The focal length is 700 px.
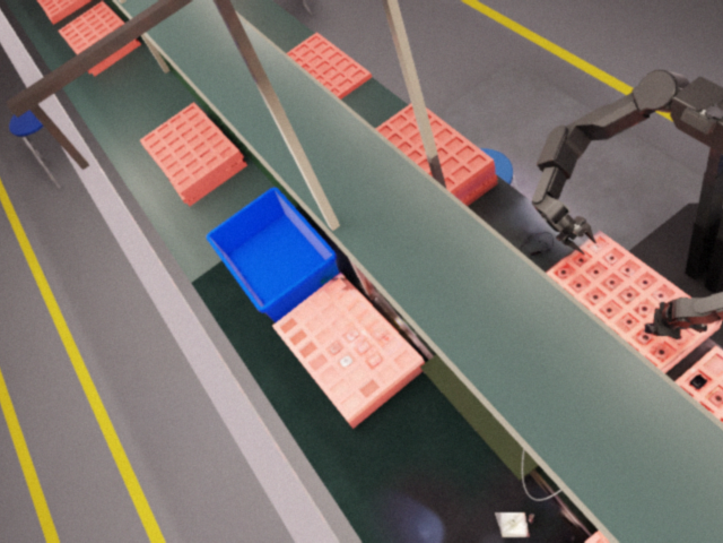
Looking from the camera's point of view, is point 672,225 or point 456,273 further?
point 672,225

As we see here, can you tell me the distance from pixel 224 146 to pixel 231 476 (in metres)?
1.531

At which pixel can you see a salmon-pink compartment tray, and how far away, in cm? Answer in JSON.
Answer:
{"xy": [320, 322], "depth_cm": 257.0}

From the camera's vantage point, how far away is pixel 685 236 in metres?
2.985

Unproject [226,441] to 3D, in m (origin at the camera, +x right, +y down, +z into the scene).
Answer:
(-0.649, 0.816, 3.330)

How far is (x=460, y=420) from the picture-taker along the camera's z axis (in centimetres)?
228.7

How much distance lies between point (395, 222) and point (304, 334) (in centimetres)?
60.6

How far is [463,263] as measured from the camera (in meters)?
2.069

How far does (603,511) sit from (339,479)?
0.938 meters

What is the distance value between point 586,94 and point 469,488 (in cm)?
258.4

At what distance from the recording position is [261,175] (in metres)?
3.175

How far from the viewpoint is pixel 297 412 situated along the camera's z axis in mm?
2462

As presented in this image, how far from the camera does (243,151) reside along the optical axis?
10.844 ft

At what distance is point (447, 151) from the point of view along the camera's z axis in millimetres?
2750

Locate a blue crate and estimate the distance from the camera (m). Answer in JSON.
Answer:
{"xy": [264, 230], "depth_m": 2.978}

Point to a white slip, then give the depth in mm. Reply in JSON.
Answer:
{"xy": [505, 519], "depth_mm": 2079}

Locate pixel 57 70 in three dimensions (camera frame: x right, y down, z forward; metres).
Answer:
(-0.654, -0.431, 1.480)

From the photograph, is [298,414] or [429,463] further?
[298,414]

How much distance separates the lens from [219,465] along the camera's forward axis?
10.729 feet

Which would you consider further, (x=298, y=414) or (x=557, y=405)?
(x=298, y=414)
